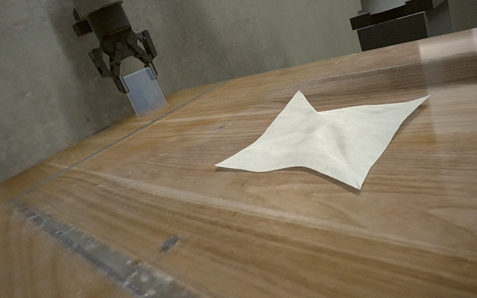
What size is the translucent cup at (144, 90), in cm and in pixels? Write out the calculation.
Real span ~ 9.5 cm
Endpoints: (136, 71), (154, 114)
Apparent span = sqrt((154 - 136)**2 + (114 - 71)**2) = 47 px
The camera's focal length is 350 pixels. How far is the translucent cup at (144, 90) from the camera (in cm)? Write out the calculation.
Distance = focal length * real span / apparent span = 350 * 9.5 / 47 = 70.7 cm
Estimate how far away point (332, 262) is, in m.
0.165
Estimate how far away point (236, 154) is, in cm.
33.1
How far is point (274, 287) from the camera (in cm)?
16.5
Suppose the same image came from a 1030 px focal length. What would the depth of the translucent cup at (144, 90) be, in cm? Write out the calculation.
Distance = focal length * real span / apparent span = 1030 * 9.5 / 47 = 208.2 cm
